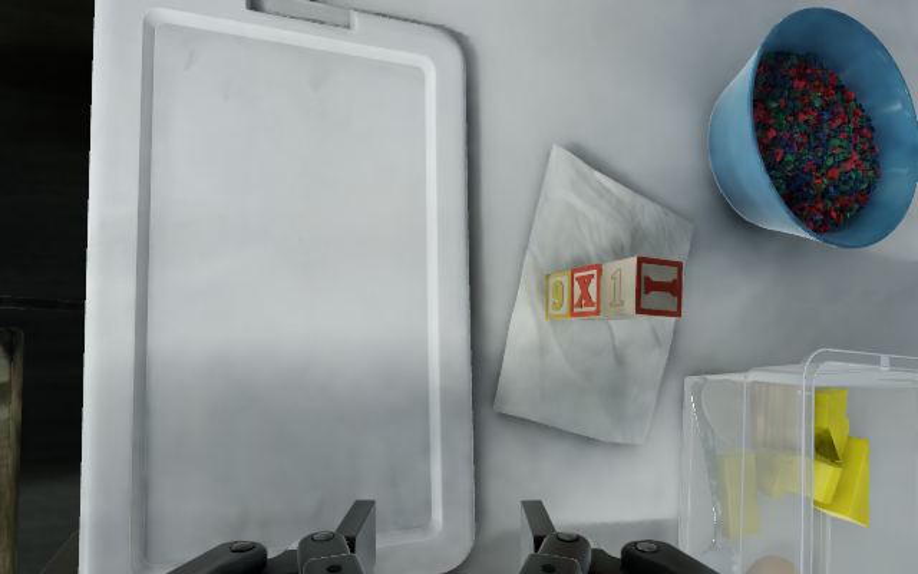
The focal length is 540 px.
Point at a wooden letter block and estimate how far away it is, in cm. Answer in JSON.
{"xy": [660, 287], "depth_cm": 27.6}
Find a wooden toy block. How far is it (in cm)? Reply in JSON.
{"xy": [590, 290], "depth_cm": 30.8}
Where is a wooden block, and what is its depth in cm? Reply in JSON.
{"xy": [561, 289], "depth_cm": 33.6}
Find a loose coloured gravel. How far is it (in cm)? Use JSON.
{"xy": [773, 155], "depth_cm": 38.9}
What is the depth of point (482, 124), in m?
0.356
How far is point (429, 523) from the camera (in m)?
0.314
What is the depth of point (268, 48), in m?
0.301
